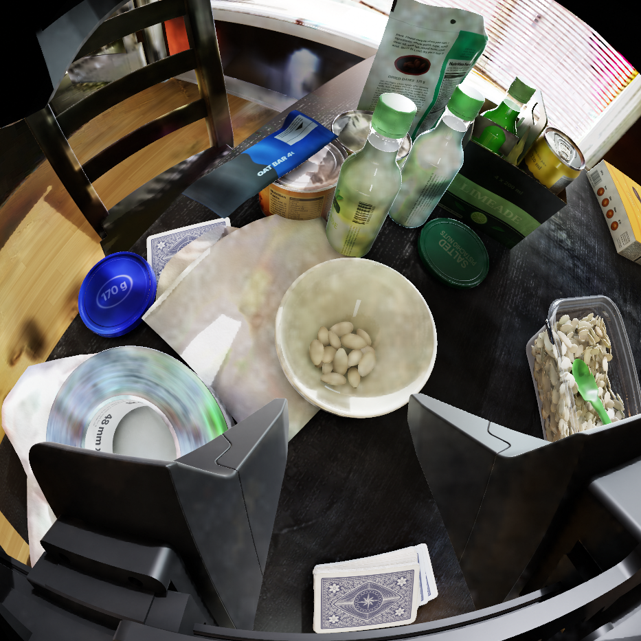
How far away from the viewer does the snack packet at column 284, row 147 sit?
about 26.5 centimetres
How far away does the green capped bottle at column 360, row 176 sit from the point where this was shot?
about 21.7 centimetres
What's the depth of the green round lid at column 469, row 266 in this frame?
about 32.6 centimetres
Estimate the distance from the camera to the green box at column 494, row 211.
about 31.4 centimetres
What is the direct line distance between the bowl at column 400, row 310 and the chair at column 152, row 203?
about 63.7 centimetres
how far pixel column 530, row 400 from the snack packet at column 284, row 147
about 34.7 centimetres
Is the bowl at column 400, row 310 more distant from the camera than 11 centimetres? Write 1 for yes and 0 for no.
1
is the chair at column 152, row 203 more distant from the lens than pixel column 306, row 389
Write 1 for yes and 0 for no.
1
